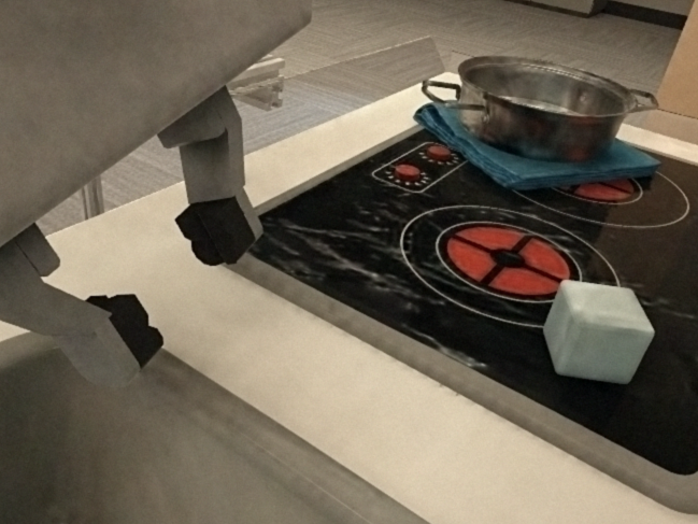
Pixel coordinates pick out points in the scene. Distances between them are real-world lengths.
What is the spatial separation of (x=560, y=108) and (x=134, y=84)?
32.3 centimetres

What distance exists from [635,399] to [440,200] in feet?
0.44

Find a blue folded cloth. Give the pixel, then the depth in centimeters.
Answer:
(507, 166), 32.4 centimeters

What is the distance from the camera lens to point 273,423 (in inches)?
6.73

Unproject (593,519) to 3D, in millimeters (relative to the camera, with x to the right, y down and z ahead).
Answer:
(65, 68, 166)

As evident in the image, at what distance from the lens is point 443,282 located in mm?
242

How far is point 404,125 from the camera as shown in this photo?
0.39 meters

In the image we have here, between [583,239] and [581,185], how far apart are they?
6.2 centimetres

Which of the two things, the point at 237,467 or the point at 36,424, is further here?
the point at 36,424

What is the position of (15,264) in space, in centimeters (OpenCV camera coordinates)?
(-6.7, 0.0, 12.1)

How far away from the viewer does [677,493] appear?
17.1 centimetres

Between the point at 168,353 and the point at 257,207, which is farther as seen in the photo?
the point at 257,207

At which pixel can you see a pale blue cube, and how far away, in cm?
(620, 326), 19.2 cm

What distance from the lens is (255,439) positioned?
166mm

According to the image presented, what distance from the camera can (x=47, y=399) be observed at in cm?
19.0

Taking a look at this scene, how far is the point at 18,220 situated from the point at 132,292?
10.8cm

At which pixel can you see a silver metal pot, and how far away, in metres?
(559, 103), 0.397 metres

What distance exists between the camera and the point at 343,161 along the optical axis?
0.33 m

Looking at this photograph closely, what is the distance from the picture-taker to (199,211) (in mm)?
180

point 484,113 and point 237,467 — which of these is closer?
point 237,467
